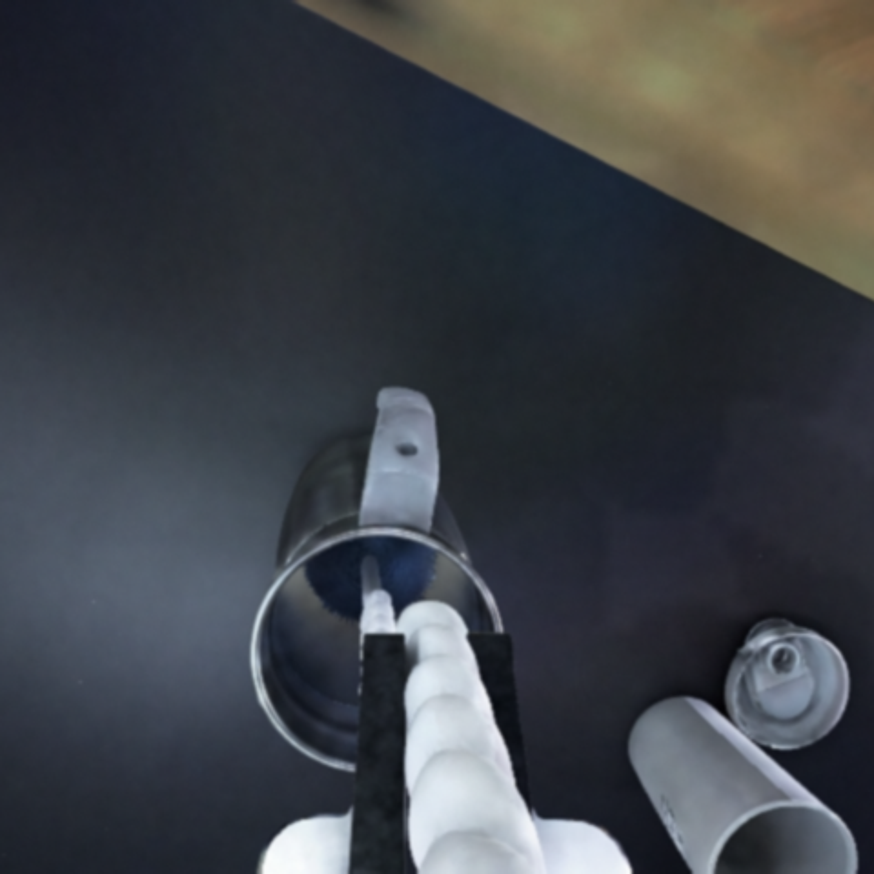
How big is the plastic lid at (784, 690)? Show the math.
Actual size ≈ 8.8 cm
Edges: (759, 742), (815, 631)
Size in pixels = √((815 - 759)² + (742 - 631)²) = 124 px
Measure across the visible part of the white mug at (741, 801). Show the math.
Actual size ≈ 7.8 cm
Edges: (686, 864), (775, 763)
Size in pixels = √((775 - 686)² + (864 - 763)²) = 135 px
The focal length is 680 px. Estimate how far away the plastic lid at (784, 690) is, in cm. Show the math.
Depth = focal length × actual size / size in pixels = 680 × 8.8 / 124 = 48.3 cm
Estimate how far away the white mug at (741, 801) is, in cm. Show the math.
Depth = focal length × actual size / size in pixels = 680 × 7.8 / 135 = 39.3 cm
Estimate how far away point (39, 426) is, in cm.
42.8
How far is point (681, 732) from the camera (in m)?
0.442
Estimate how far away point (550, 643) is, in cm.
47.3
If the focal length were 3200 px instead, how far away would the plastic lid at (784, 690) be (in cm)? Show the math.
Depth = focal length × actual size / size in pixels = 3200 × 8.8 / 124 = 227.1 cm
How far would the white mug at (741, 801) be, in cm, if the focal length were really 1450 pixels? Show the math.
Depth = focal length × actual size / size in pixels = 1450 × 7.8 / 135 = 83.8 cm
